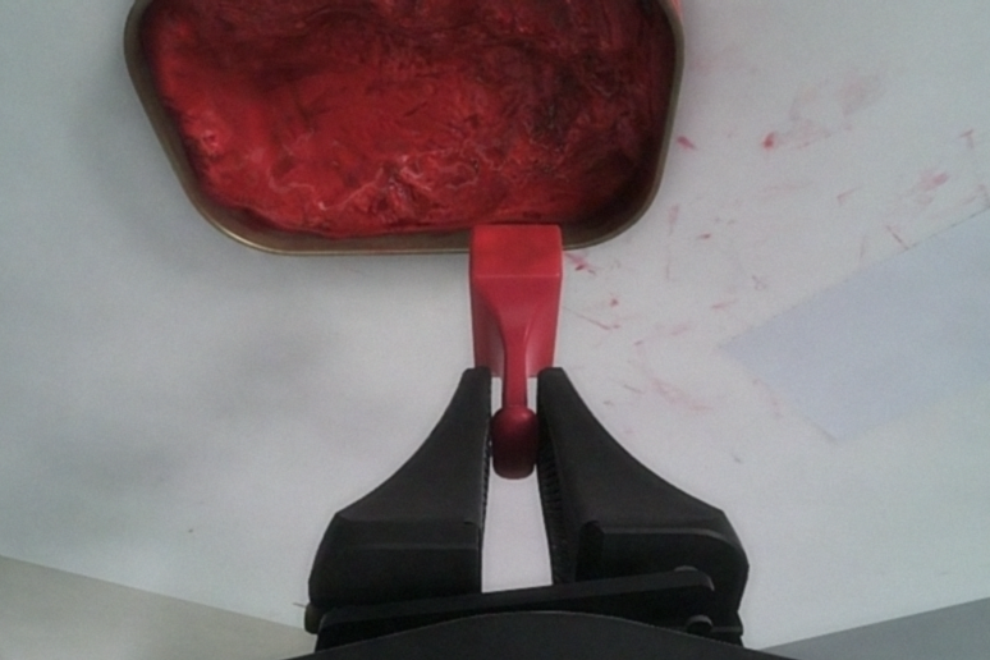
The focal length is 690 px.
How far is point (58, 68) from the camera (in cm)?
18.8
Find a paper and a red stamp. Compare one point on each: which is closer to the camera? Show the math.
Paper: at (930, 314), depth ≈ 26.3 cm
Red stamp: at (523, 289), depth ≈ 15.5 cm
Depths: 15.5 < 26.3
Answer: red stamp
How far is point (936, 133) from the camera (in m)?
0.202
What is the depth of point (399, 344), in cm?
28.2
